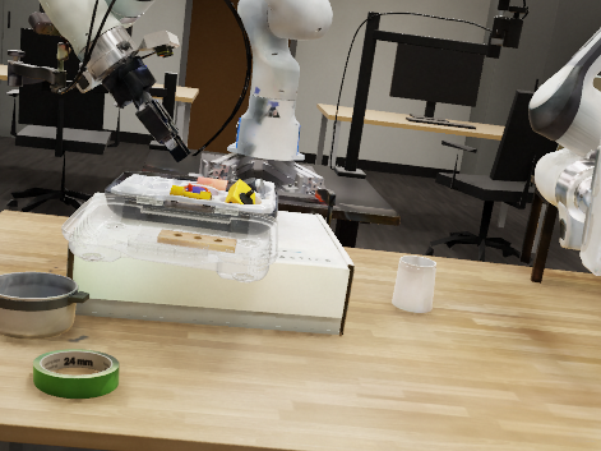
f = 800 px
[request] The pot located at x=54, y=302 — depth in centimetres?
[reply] approximately 105 cm
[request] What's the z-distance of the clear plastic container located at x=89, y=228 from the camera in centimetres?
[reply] approximately 118 cm
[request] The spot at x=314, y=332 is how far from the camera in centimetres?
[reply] approximately 122 cm
